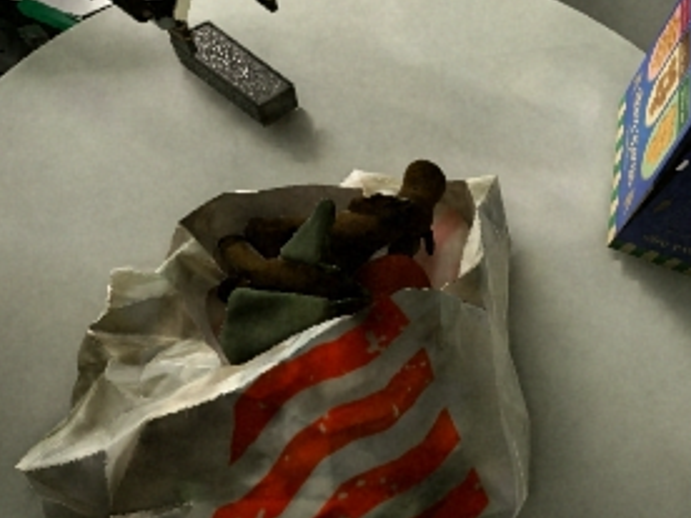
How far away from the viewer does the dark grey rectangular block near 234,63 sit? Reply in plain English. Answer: It's about 57.1 centimetres away.
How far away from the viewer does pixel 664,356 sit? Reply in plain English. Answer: Approximately 40.8 centimetres.
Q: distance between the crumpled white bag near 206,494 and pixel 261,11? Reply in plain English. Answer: Just about 54.2 centimetres.
